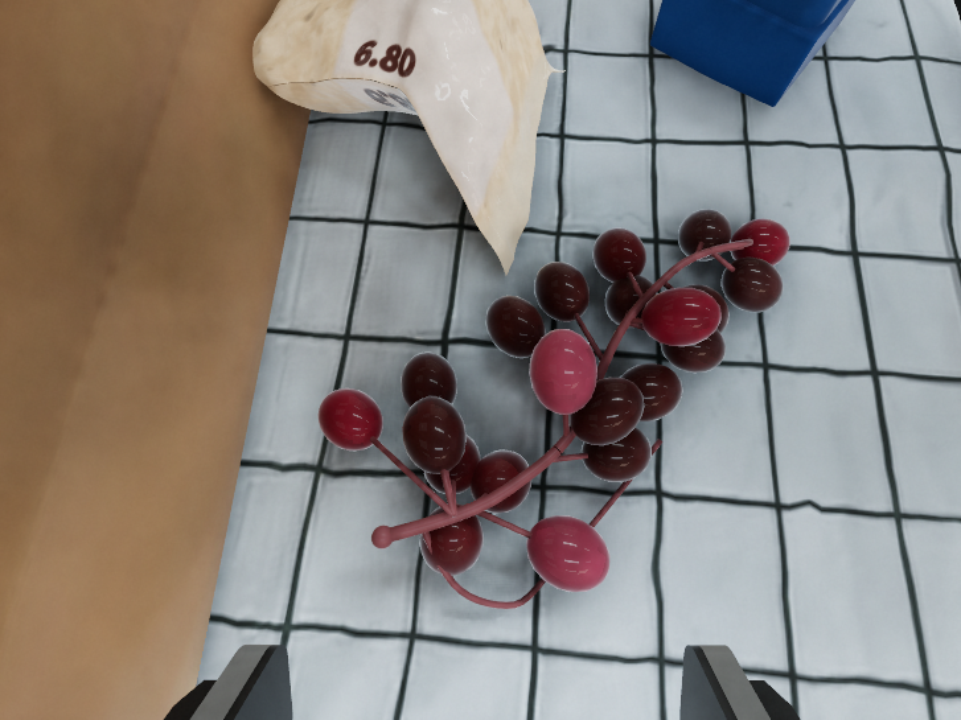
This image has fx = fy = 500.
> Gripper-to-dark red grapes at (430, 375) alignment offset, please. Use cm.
2.0 left, 4.2 up
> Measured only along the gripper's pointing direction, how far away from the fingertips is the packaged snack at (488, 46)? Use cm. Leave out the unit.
10.7
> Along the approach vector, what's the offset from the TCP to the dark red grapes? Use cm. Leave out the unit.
6.8
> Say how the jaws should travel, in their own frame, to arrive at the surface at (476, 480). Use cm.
0.5 left, 1.4 up, 5.5 forward
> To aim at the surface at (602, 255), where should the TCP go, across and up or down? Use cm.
3.7 right, 7.9 up
